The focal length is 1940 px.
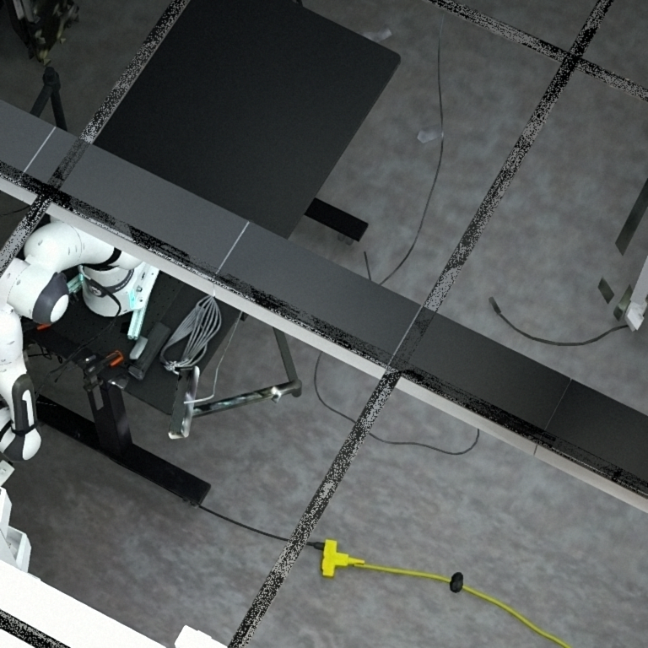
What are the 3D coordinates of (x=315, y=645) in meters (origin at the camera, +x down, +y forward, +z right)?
(0.918, 5.520, -0.023)

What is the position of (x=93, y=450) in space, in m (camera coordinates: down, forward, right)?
(0.378, 5.758, -0.687)

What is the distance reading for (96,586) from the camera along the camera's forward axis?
18.316 feet

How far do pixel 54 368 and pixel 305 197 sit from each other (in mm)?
1221

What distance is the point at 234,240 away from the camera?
2.974 meters

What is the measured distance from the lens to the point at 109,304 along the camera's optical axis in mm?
4799

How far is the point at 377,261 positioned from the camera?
19.811 feet

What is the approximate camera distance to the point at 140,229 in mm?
2980

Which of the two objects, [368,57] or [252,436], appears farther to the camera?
[252,436]

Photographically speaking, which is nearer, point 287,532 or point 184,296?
point 184,296

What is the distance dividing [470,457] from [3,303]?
1.934m

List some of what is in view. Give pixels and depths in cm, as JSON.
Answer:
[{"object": "tied grey cable", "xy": [188, 325], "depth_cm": 487.2}, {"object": "dark grey block", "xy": [155, 337], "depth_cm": 482.7}]

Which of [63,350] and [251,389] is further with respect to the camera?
[251,389]

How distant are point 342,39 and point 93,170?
232.4cm

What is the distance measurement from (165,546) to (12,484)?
496 millimetres

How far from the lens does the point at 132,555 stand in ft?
18.451

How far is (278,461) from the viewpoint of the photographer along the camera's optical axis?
5754mm

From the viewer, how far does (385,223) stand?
6.096 meters
